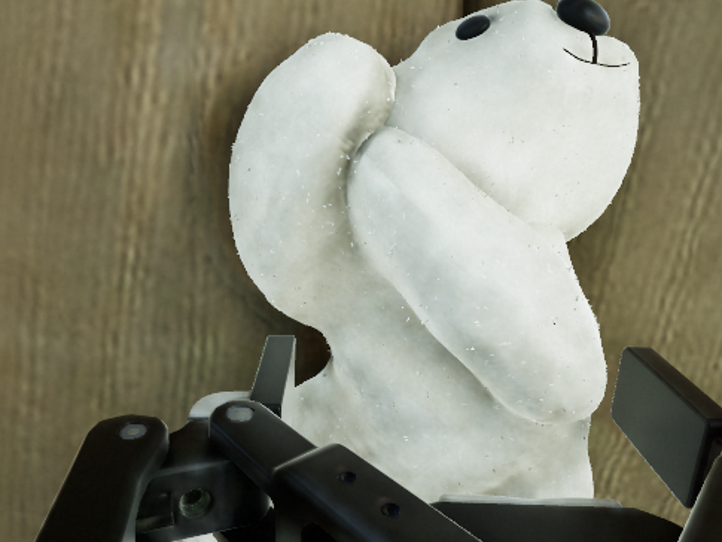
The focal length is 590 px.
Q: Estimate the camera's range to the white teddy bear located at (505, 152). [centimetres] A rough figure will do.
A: 14 centimetres.
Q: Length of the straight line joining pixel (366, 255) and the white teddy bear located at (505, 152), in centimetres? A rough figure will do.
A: 4 centimetres.
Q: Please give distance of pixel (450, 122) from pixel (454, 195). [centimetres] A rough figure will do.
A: 2 centimetres.
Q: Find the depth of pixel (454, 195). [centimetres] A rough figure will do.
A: 12 centimetres.
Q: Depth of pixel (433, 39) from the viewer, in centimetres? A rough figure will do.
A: 15 centimetres.
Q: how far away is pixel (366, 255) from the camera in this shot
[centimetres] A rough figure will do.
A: 14 centimetres.
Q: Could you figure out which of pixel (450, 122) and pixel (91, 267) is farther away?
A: Pixel (91, 267).
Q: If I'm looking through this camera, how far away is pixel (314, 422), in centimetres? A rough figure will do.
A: 17 centimetres.
